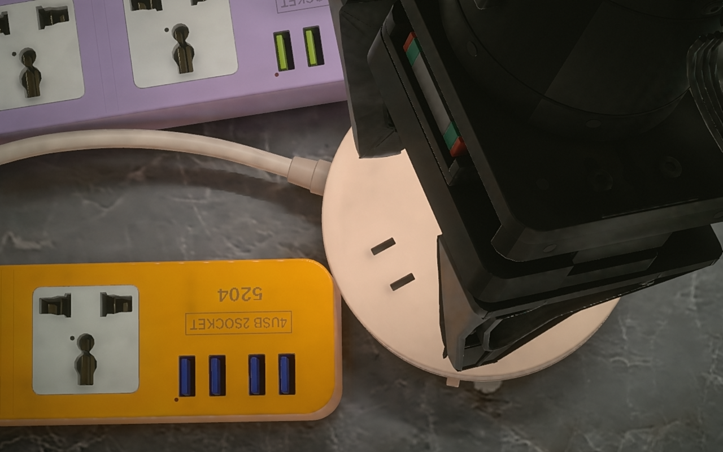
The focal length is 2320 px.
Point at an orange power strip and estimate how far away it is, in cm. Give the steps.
Location: (234, 349)
Opposite edges: (168, 261), (171, 423)
Span in pixels = √((171 − 168)² + (423 − 261)²) = 162 px
Real span ≈ 5.1 cm
Distance = focal length × real span / span in pixels = 2320 × 5.1 / 162 = 73.0 cm
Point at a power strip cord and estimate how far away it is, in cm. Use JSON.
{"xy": [21, 150], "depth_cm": 73.8}
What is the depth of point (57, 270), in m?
0.731
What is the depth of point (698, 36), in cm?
48.1
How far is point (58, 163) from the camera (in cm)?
76.8
